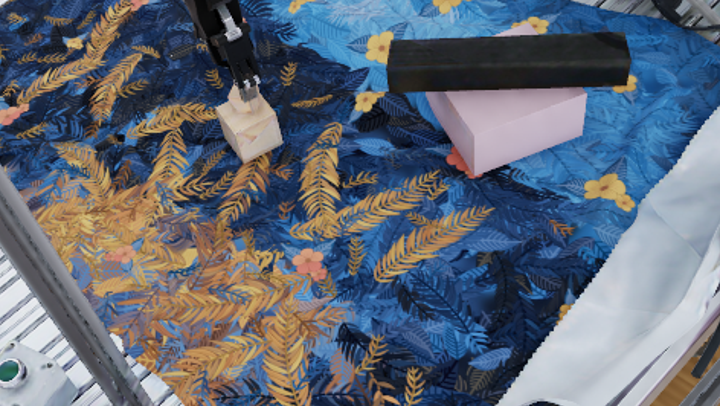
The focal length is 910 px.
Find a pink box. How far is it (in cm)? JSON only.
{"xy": [539, 113], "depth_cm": 106.4}
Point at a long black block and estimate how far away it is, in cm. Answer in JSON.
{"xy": [527, 60], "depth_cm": 105.2}
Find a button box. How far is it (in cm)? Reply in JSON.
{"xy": [26, 405], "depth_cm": 96.4}
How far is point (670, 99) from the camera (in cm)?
111.2
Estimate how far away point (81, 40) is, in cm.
141.2
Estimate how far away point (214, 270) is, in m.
1.10
